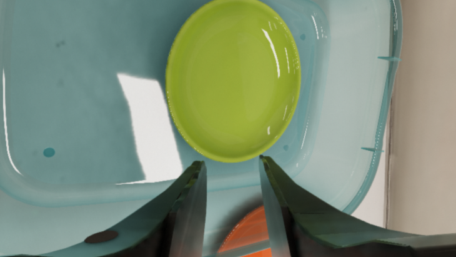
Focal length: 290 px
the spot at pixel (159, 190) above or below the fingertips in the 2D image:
Below
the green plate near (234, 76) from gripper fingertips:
151 millimetres
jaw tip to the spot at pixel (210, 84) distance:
137 millimetres
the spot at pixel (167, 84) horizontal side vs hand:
Left
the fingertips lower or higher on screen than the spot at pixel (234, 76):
Lower
